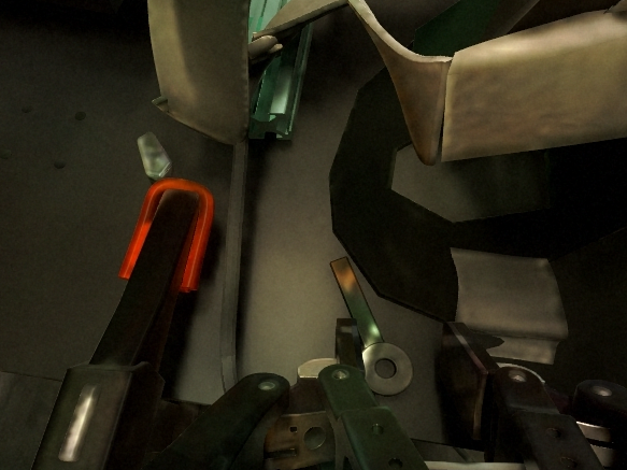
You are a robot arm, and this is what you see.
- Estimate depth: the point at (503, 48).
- About 10.3 centimeters from the camera.
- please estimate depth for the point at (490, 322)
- Around 18.1 centimeters.
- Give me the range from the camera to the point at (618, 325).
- 18.8 centimeters or so.
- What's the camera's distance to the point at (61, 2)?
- That's 19.6 centimeters.
